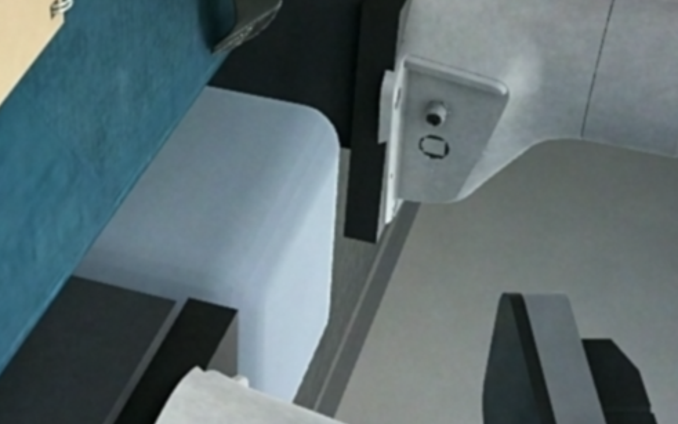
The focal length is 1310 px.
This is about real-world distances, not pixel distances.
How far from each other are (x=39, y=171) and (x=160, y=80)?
0.111 m

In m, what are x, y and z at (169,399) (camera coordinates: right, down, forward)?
(-0.077, 0.085, 0.584)

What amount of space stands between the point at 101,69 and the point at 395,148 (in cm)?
53.9

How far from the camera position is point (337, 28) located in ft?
3.114

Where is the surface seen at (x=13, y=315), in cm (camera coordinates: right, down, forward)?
(-11.3, 3.6, 44.5)

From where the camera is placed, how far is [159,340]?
627 mm

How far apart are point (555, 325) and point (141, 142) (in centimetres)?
40.5

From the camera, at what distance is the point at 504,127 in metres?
0.971

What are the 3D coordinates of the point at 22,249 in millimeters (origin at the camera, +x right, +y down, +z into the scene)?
(-108, 13, 442)

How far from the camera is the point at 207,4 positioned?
0.580 metres

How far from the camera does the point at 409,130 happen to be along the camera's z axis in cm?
99.3

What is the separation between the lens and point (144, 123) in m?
0.533

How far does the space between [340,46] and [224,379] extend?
1.287 ft

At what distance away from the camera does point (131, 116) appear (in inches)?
20.37

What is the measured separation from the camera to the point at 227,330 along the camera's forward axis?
641 millimetres

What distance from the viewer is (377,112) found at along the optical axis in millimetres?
962
